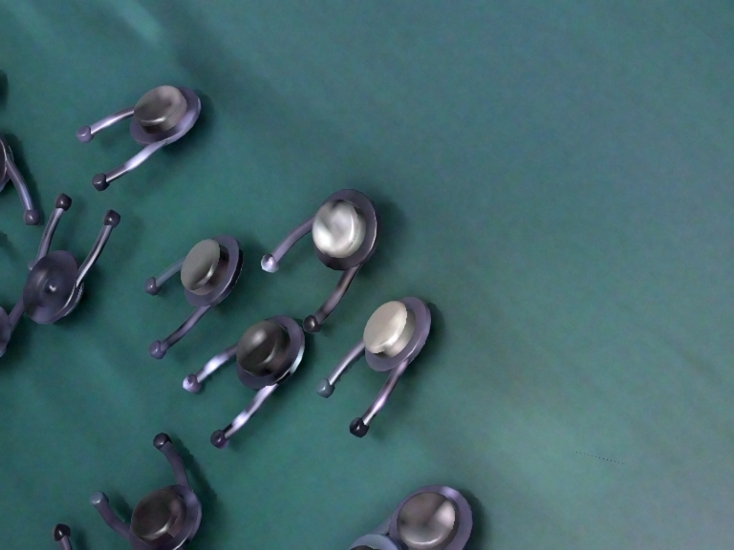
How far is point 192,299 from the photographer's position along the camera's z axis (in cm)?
45.6

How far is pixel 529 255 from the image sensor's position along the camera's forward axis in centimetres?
43.4

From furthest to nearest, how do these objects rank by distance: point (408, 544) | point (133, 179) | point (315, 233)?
point (133, 179) > point (315, 233) > point (408, 544)

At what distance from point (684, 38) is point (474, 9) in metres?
0.05

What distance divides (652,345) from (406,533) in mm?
59

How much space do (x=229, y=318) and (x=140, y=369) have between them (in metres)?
0.02

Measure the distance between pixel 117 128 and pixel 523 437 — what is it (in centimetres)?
13.1

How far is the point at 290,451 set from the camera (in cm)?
44.6

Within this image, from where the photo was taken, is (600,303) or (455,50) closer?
(600,303)

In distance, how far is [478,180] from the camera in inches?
17.51

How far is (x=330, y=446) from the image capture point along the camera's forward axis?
1.451 feet

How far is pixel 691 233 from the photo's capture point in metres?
0.42

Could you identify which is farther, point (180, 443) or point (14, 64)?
point (14, 64)

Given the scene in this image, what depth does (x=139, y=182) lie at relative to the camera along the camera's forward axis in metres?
0.49

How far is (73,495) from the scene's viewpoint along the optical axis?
0.47 meters

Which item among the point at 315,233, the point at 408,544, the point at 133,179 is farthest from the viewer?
the point at 133,179

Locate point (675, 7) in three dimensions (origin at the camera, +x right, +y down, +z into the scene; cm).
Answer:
(6.2, -5.4, 43.5)

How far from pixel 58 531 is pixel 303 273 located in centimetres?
7.5

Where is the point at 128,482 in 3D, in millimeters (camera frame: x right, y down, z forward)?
(-51, 44, 463)

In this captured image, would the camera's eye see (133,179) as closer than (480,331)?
No

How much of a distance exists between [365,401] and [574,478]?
0.164 feet

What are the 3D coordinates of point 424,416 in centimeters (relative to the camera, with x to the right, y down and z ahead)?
(1.2, 2.8, 43.4)

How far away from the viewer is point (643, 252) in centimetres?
42.2
